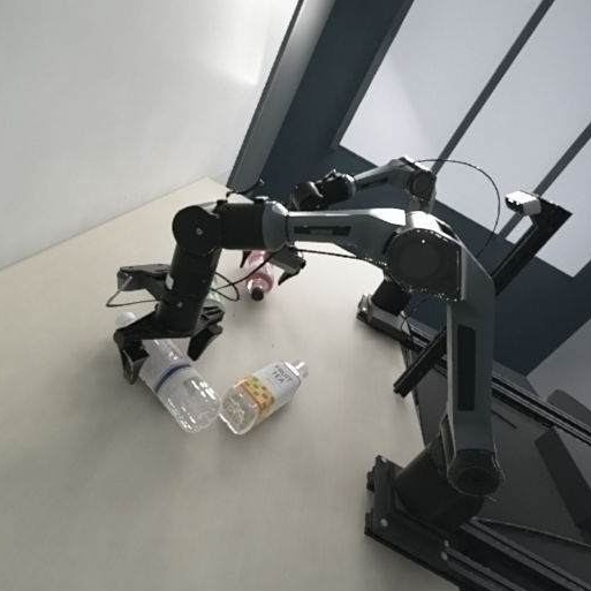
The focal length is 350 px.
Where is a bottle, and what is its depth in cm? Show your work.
Location: (258, 392)
Edges: (248, 376), (274, 411)
Apparent size = sqrt((274 - 248)**2 + (411 - 376)**2) = 44 px
Actual size ~ 7.1 cm
Depth = focal length * actual size / apparent size = 350 * 7.1 / 44 = 56.5 cm
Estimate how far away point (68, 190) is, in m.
0.64
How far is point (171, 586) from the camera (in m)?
0.35
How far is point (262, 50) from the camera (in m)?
1.33
